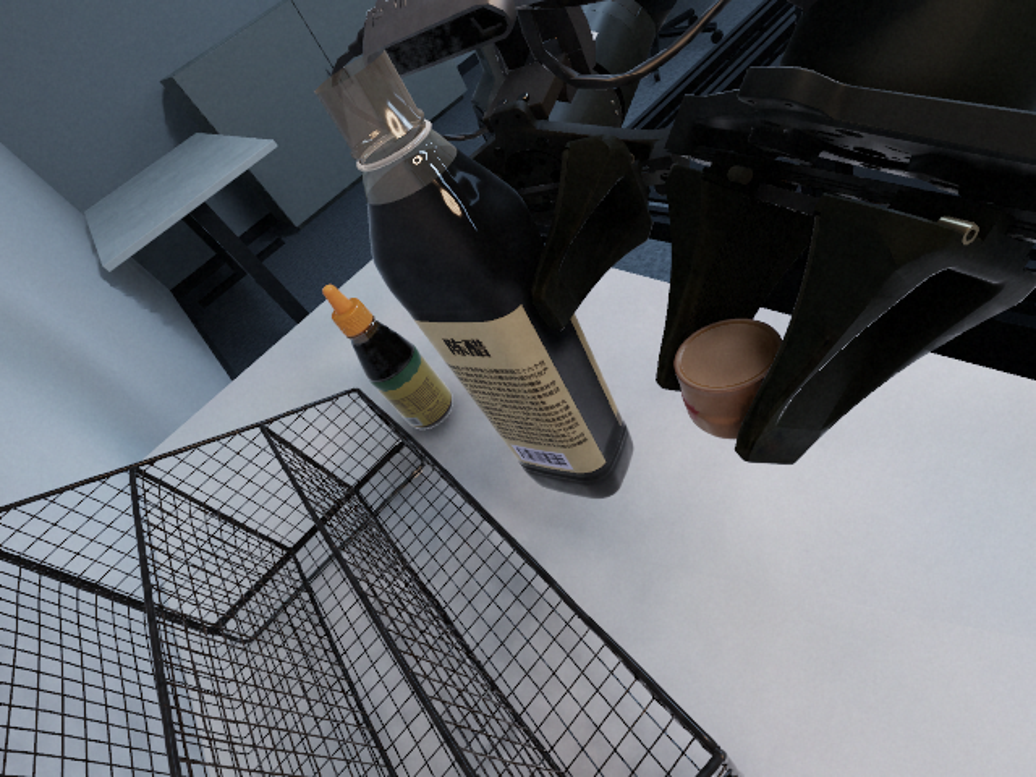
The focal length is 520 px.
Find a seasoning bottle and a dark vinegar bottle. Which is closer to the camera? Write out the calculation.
Seasoning bottle: at (426, 410), depth ≈ 52.6 cm
Dark vinegar bottle: at (565, 442), depth ≈ 26.2 cm
Depths: 26.2 < 52.6
Answer: dark vinegar bottle
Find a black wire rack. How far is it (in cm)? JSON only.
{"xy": [174, 769], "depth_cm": 19.1}
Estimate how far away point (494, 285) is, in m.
0.193
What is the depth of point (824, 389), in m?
0.141
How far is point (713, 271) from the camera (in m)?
0.164
